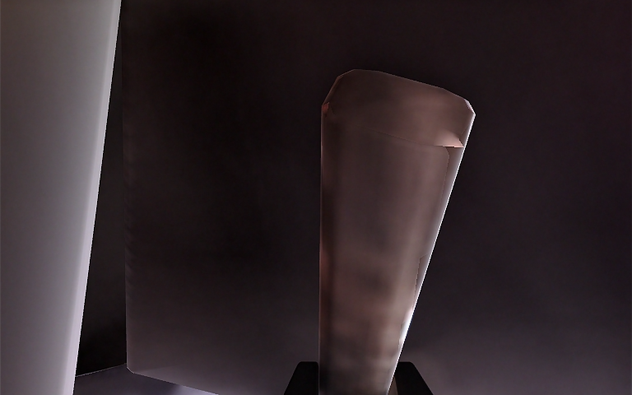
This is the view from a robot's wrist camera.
Input: What depth does the camera see the surface at <300, 109> at (cm)? Number only.
Output: 8.2
Input: How far is the long thin stick @ <364, 173> located from the surface at <300, 109> (cm)? Number only.
Output: 2.6
Input: What's the depth to the surface at <309, 59> (cm)? Number only.
Output: 7.5
